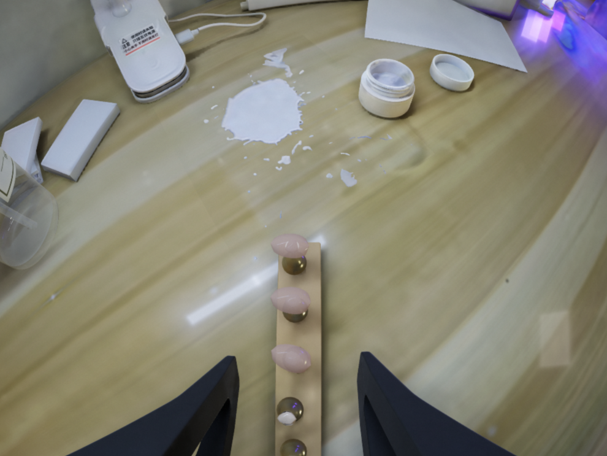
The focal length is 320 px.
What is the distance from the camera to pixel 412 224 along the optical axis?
16.3 cm

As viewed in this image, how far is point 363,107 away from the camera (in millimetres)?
196

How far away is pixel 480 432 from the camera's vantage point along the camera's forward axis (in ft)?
0.39

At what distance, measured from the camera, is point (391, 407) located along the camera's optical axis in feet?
0.20

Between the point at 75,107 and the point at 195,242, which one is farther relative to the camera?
the point at 75,107

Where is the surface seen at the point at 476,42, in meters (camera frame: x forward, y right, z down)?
(0.234, 0.158, -0.170)

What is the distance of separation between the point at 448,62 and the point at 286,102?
13.4 cm

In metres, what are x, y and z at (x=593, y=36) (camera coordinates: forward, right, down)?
(0.281, 0.430, -0.284)

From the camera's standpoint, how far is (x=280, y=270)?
0.15 m

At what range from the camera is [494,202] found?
16.8 centimetres

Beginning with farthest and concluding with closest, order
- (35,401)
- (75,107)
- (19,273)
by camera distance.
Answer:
1. (75,107)
2. (19,273)
3. (35,401)

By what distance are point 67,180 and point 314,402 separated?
0.20 meters

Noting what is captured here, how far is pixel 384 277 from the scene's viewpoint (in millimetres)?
152

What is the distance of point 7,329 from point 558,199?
36.9 centimetres

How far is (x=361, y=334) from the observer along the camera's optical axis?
0.14 m

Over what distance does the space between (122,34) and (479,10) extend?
0.34 metres

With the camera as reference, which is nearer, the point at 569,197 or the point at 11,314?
the point at 11,314
